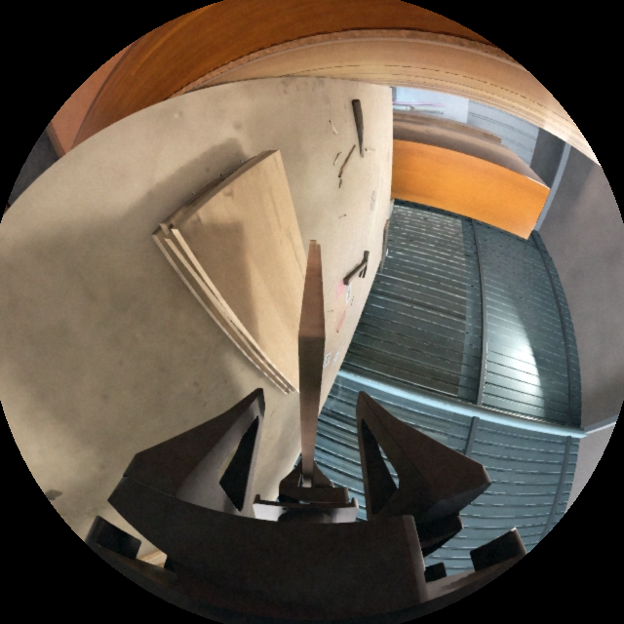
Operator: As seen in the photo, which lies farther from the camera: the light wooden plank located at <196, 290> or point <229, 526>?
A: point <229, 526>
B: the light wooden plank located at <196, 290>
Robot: B
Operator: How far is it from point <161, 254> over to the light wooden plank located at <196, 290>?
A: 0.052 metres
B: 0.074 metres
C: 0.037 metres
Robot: A
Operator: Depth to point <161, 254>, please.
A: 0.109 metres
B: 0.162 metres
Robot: B
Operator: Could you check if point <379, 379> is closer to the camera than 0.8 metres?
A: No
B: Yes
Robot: A
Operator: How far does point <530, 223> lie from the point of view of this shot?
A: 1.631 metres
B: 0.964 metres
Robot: B
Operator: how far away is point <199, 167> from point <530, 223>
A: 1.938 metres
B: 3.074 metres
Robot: A
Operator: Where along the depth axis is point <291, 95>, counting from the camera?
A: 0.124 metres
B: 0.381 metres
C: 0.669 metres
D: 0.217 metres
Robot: D
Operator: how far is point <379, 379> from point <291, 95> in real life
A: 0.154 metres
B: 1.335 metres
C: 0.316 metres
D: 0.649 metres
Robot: B
